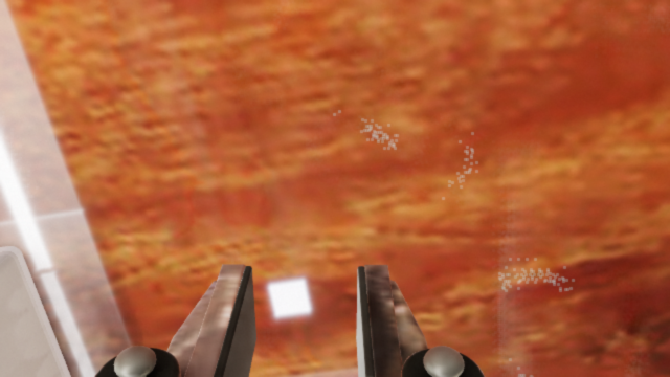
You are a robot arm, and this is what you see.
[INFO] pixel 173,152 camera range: 21 cm
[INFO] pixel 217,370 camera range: 9 cm
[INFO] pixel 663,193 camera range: 22 cm
